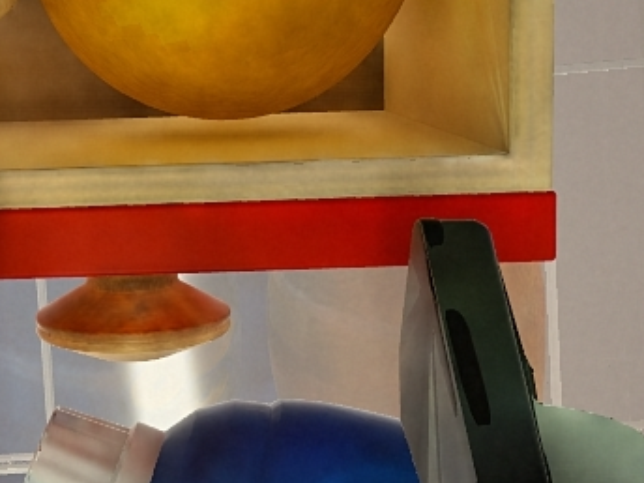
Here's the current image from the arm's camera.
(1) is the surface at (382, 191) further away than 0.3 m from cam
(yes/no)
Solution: no
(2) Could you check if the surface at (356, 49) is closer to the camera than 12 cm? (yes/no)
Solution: no
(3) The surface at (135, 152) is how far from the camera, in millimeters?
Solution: 182
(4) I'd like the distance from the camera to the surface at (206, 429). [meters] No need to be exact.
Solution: 0.24
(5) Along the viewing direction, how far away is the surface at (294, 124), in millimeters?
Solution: 226
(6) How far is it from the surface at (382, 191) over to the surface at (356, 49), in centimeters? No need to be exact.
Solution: 4
